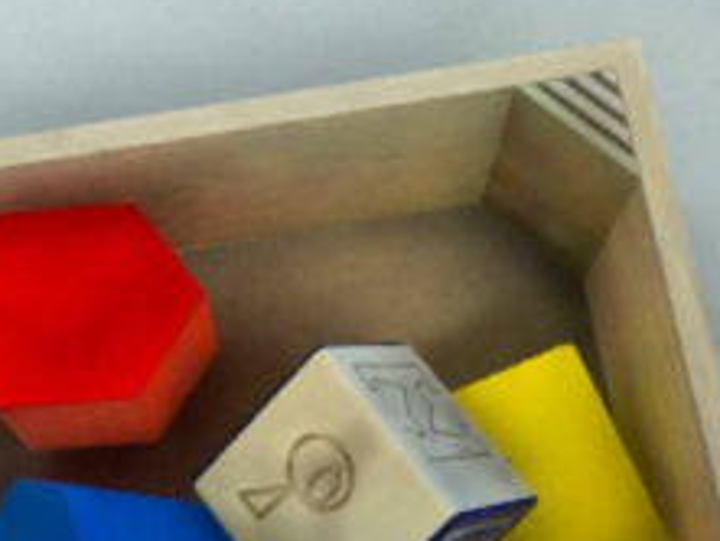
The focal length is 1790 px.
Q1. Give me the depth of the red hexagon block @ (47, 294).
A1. About 26.4 centimeters.

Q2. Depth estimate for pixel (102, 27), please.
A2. About 32.1 centimeters.

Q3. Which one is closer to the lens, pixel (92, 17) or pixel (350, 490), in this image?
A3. Pixel (350, 490).

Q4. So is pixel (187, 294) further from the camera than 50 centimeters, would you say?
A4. No.

